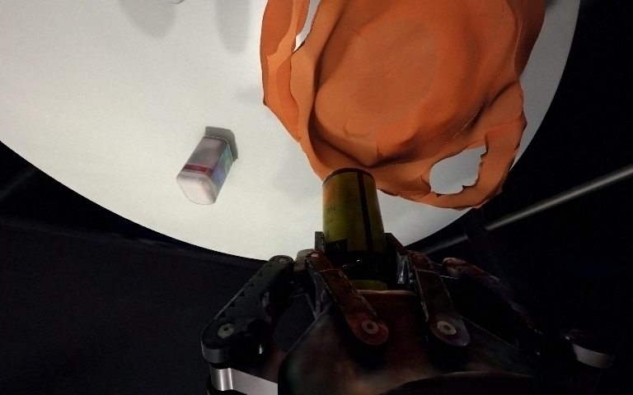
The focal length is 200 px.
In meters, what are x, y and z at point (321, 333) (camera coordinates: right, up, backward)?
(0.002, -0.048, -0.070)

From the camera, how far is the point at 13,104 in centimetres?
29.6

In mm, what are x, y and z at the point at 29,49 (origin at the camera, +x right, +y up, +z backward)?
(-337, 174, -235)

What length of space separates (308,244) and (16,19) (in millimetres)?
610

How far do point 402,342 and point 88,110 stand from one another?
46.6cm

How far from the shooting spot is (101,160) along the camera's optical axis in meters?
0.382

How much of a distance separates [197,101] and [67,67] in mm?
152

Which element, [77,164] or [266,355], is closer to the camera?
[266,355]

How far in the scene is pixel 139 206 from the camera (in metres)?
0.509

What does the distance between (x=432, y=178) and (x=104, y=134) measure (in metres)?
0.562

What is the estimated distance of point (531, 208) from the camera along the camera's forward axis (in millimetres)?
685

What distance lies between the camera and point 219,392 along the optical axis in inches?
2.70

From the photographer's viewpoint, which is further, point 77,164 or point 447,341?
point 77,164

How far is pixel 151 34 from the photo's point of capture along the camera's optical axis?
21.5cm

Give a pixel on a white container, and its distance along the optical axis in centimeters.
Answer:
(203, 164), 27.7 centimeters

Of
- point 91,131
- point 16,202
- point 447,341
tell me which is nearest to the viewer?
point 447,341

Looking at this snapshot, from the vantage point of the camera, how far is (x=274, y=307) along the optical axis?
0.096 m

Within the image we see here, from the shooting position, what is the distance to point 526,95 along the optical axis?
238mm
